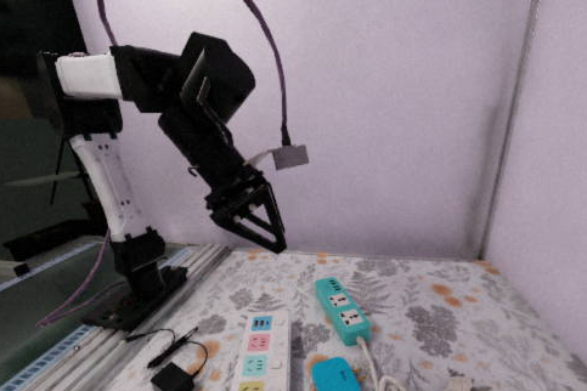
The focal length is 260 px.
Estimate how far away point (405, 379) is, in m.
0.371
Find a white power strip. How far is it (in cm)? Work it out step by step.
Location: (269, 370)
Opposite edges: (234, 373), (290, 374)
Apparent size = sqrt((290 - 234)^2 + (374 - 373)^2) = 56 px
Physical size ≈ 8.0 cm
Distance = focal length * physical size / apparent size = 260 * 8.0 / 56 = 37.1 cm
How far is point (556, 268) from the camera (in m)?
0.427
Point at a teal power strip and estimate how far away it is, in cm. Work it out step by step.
Location: (331, 290)
Opposite edges: (329, 319), (355, 303)
Apparent size = sqrt((355 - 329)^2 + (319 - 303)^2) = 31 px
Physical size ≈ 5.8 cm
Distance = focal length * physical size / apparent size = 260 * 5.8 / 31 = 48.6 cm
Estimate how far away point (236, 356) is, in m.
0.427
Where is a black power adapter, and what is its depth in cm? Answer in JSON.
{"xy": [174, 386], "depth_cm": 35.6}
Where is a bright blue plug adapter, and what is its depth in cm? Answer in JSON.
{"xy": [339, 378], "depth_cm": 36.2}
